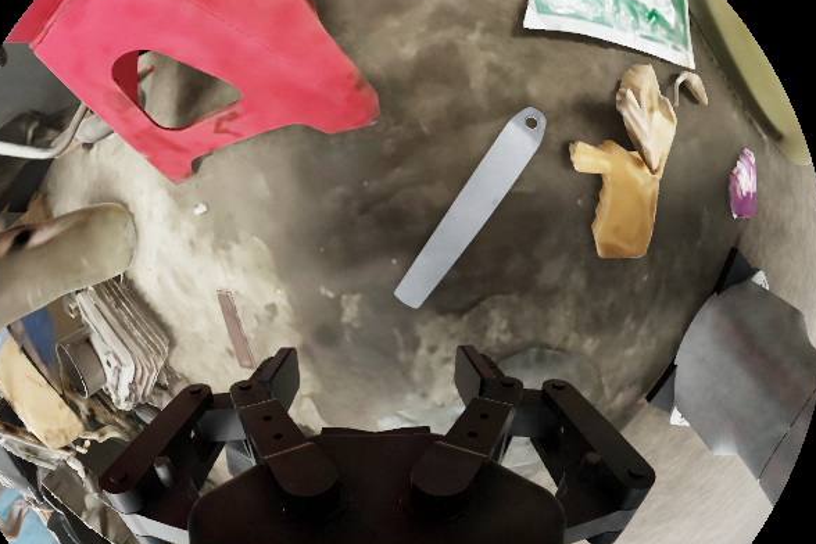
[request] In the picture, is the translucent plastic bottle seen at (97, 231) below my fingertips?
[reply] No.
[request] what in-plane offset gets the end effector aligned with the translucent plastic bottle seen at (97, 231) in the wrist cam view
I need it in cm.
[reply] 27.4 centimeters left and 7.8 centimeters up should do it.
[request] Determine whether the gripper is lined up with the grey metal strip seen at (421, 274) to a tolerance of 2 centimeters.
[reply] no
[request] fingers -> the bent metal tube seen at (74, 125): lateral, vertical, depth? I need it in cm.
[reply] I'd say 23.2 centimeters left, 16.1 centimeters up and 1.6 centimeters forward.
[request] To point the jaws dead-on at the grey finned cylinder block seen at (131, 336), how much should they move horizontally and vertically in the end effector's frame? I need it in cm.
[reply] The alignment correction needed for the grey finned cylinder block seen at (131, 336) in the gripper's own frame is 26.9 centimeters left and 3.8 centimeters down.
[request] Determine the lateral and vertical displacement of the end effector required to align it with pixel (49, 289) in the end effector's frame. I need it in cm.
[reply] The alignment correction needed for pixel (49, 289) in the tool frame is 29.4 centimeters left and 3.2 centimeters up.
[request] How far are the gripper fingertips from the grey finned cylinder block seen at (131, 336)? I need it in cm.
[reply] Something like 29.2 centimeters.
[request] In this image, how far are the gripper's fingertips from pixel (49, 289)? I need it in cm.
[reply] Approximately 29.6 centimeters.
